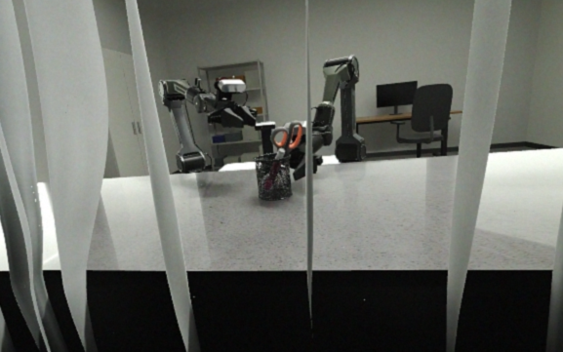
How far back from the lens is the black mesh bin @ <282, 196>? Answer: Roughly 676 mm from the viewpoint.
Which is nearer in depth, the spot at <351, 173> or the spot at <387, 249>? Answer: The spot at <387, 249> is nearer the lens.
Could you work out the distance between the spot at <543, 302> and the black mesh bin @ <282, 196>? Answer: I'd say 458 mm.
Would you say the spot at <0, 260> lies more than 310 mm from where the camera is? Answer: Yes
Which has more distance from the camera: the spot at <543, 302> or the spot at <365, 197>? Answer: The spot at <365, 197> is further.
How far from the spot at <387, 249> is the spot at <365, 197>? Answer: The distance is about 229 mm.
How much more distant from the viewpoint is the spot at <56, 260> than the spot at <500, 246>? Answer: Approximately 63 mm.
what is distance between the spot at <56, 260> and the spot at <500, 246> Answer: Just about 671 mm.
